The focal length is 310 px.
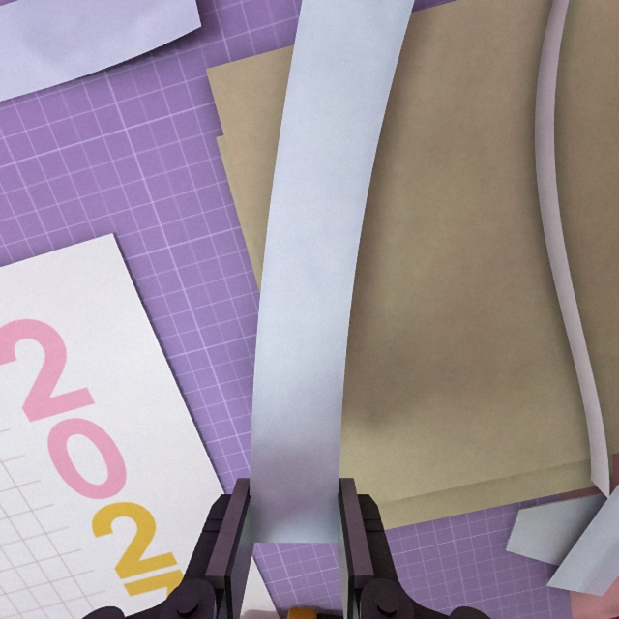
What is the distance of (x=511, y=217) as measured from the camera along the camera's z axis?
135 mm

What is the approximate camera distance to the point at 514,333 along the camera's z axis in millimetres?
147

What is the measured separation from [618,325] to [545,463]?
0.259ft

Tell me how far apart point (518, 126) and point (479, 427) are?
0.457ft

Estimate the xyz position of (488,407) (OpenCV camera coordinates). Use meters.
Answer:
(0.090, 0.049, 0.155)

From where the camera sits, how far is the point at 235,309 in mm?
146

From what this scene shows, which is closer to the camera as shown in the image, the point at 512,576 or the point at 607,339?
the point at 607,339

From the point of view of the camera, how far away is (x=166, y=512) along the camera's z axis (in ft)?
0.555

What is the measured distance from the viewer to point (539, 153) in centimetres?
12.6

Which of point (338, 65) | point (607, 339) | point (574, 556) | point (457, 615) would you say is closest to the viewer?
point (457, 615)

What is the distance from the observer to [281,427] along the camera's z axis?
104 mm

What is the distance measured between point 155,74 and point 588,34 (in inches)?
6.73

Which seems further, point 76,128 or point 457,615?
point 76,128

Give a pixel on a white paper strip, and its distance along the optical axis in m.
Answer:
[305, 417], 0.104 m

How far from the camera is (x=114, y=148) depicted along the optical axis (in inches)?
5.13

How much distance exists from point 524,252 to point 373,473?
130 mm

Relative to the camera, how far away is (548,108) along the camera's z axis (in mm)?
117

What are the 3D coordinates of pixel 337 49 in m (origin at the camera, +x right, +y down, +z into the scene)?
(0.008, -0.079, 0.093)
